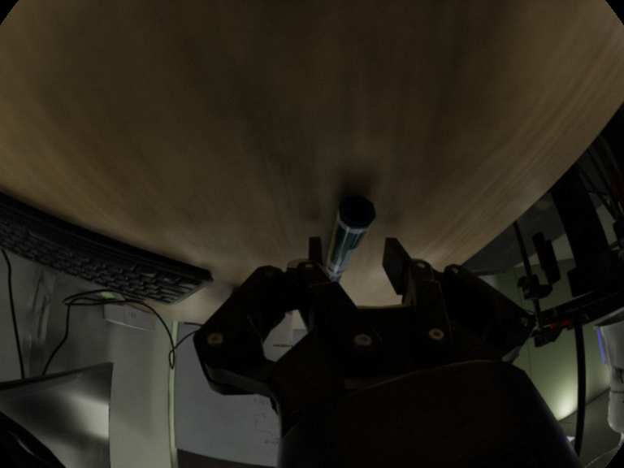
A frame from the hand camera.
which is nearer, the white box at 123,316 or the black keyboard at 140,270 the black keyboard
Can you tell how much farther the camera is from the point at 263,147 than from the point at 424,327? approx. 1.0 inches
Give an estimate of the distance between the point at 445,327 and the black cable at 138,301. approx. 23.5 inches
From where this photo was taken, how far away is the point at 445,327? approx. 3.0 inches
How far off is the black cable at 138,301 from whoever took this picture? approx. 18.6 inches
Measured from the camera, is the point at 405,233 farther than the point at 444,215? yes
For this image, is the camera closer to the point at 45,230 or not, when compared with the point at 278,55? no
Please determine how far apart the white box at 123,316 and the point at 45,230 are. approx. 20.2 inches
